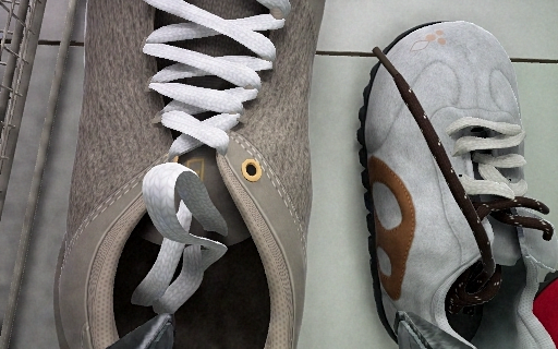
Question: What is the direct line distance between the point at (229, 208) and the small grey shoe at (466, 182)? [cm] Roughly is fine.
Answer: approx 10 cm

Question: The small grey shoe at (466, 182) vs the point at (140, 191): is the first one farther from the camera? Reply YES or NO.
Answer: YES

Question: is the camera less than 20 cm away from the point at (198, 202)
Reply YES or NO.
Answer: YES

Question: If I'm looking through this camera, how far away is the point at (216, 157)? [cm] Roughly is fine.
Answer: Close to 13 cm.

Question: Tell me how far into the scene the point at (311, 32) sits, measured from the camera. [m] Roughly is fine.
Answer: It's 0.17 m away.

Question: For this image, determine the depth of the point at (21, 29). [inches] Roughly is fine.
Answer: About 6 in.

